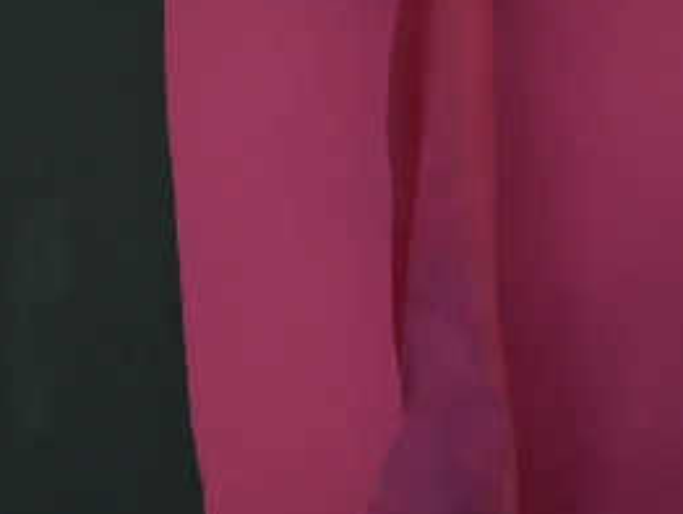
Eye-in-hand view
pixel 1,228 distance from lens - 225 mm
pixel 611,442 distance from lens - 149 mm
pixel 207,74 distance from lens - 191 mm
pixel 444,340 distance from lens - 116 mm
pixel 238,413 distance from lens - 189 mm
